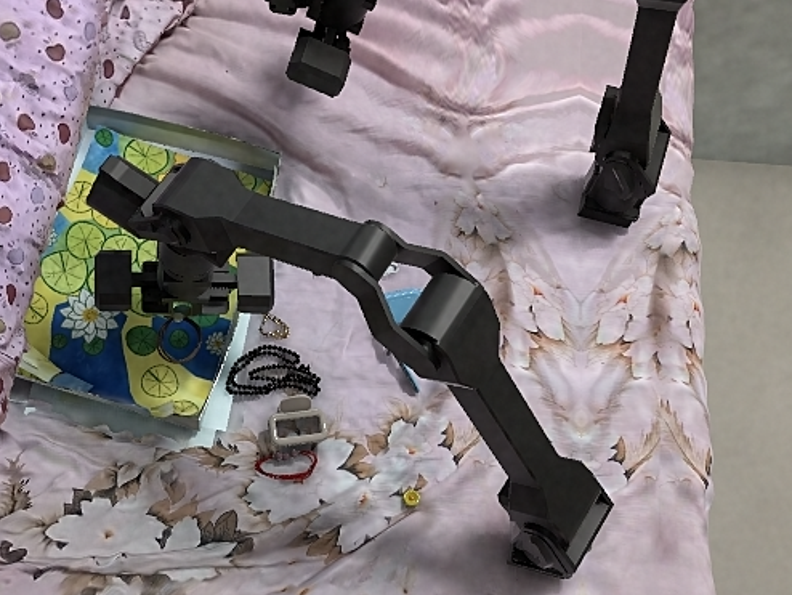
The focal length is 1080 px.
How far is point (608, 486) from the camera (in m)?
1.184
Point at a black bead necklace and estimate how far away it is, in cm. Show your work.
Pixel: (249, 387)
Endpoints: (231, 370), (309, 370)
Size in the image = 309 - 231 = 78 px
Physical size ≈ 8.8 cm
Depth = focal length · physical size / size in the image = 1080 · 8.8 / 78 = 121.8 cm
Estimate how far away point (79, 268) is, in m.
1.279
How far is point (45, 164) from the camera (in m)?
1.149
